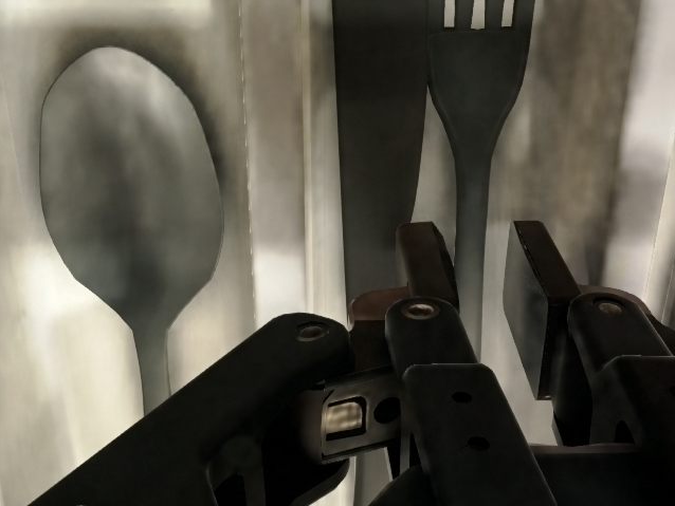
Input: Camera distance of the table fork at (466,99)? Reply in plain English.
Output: In camera coordinates, the table fork at (466,99) has a depth of 0.168 meters.
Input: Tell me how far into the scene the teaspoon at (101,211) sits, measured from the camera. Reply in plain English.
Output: The camera sees the teaspoon at (101,211) at a depth of 0.176 meters.
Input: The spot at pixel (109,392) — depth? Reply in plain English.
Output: The spot at pixel (109,392) has a depth from the camera of 0.199 meters.
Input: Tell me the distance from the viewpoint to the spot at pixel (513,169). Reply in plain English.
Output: The camera sees the spot at pixel (513,169) at a depth of 0.177 meters.
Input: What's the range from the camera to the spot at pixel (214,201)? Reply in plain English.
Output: The spot at pixel (214,201) sits 0.169 meters from the camera.
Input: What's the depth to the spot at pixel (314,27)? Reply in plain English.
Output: Along the camera's viewing axis, the spot at pixel (314,27) is 0.158 meters out.
